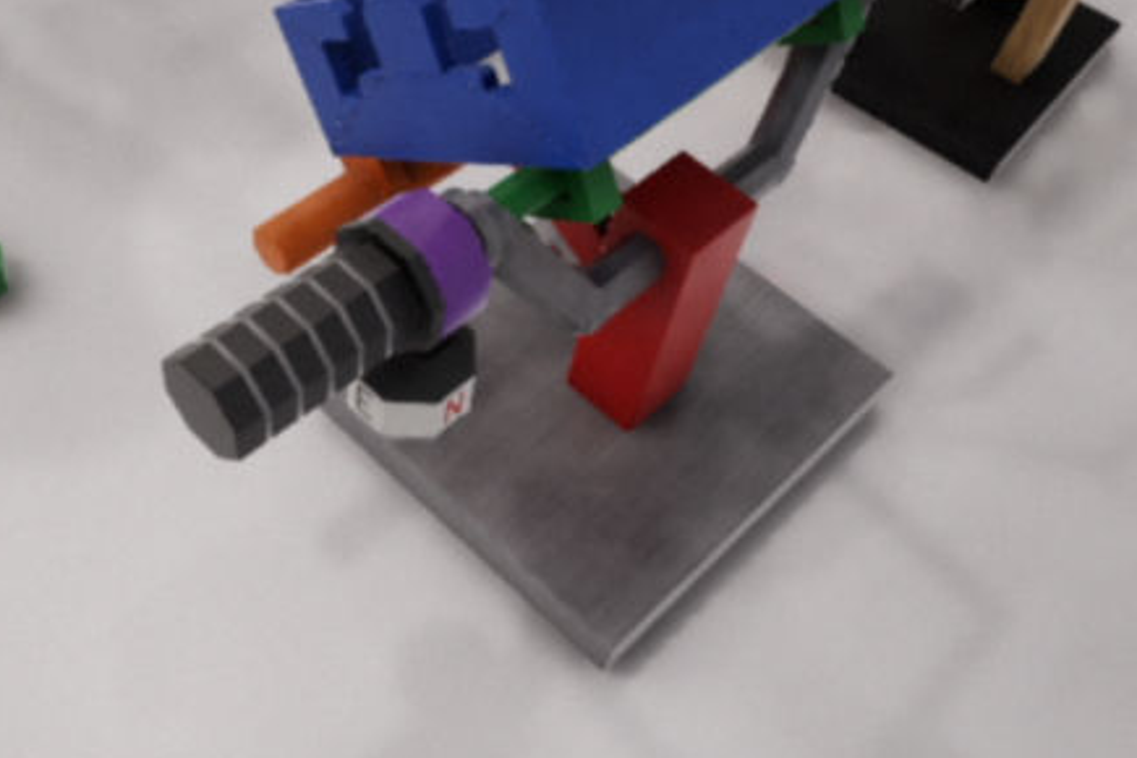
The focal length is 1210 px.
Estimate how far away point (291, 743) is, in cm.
34.4
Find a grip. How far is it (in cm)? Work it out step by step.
Location: (375, 317)
Edge pixels: (178, 409), (425, 263)
Size in the image = sqrt((425 - 178)^2 + (409 - 263)^2) = 287 px
Real size: about 5.7 cm
Depth = focal length * real size / size in the image = 1210 * 5.7 / 287 = 24.0 cm
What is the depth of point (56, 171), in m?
0.456
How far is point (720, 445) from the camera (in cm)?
39.3
